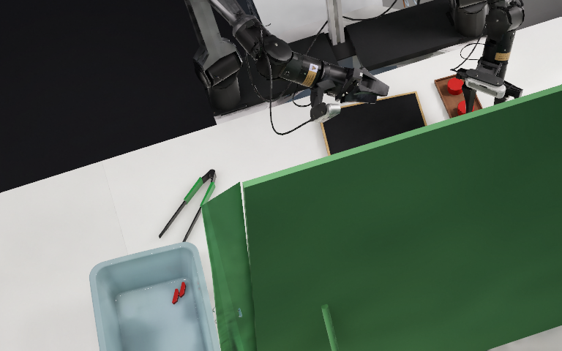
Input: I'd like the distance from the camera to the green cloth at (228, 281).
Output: 1.85 metres
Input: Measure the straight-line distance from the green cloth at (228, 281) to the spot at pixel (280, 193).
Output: 0.21 metres
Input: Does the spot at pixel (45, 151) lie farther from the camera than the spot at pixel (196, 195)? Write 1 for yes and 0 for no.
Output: 1
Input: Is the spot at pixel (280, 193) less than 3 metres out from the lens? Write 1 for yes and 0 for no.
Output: 1
